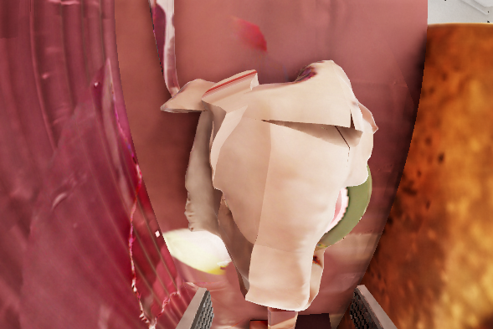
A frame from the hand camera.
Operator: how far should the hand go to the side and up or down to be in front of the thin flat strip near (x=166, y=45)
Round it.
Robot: Left by 0.08 m, then up by 0.16 m
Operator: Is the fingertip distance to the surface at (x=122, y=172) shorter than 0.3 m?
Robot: Yes
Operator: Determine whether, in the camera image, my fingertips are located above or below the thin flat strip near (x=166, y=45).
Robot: Below
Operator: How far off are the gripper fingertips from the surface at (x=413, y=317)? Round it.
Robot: 0.13 m
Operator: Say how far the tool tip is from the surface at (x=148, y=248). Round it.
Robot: 0.14 m
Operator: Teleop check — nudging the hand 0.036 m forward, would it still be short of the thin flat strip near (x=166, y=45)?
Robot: No
